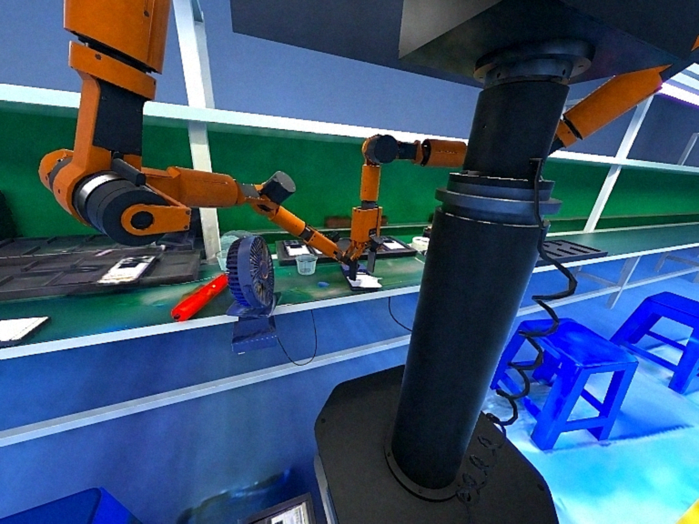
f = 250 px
**How far is point (346, 276) from me, looking through this camera? Say it as you would aloud.**
seventy-three centimetres

**which one is more distant the black tray near (382, 253) or the dark blue desk fan near (245, 267)**
the black tray

**Checking: how far is the blue plastic stool near (599, 355) from my camera right now? Say it as you would aloud.**
ninety-five centimetres

**Identify whichever of point (516, 149) and point (106, 318) lies farther from the camera.**
point (106, 318)

**Can you see whether point (659, 377) or point (24, 508) is farther from the camera?**
point (659, 377)

**What's the straight distance from the blue plastic stool near (599, 355) over to the black tray near (382, 253)? Say it as you would aloud.**
ninety-two centimetres

